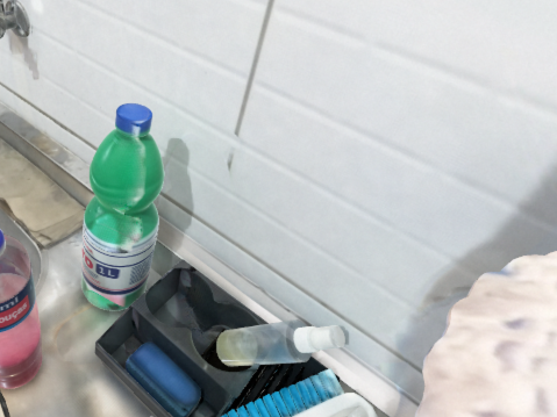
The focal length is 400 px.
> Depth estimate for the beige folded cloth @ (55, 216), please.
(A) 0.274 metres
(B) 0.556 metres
B
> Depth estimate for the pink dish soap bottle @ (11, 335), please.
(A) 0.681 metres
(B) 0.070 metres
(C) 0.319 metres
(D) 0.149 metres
C
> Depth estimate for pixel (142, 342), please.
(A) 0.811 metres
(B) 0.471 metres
B
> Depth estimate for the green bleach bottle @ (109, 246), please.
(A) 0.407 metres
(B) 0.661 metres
A
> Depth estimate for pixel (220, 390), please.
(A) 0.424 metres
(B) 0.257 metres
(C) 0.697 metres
A
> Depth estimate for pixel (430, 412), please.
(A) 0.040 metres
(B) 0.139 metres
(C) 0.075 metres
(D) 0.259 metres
B
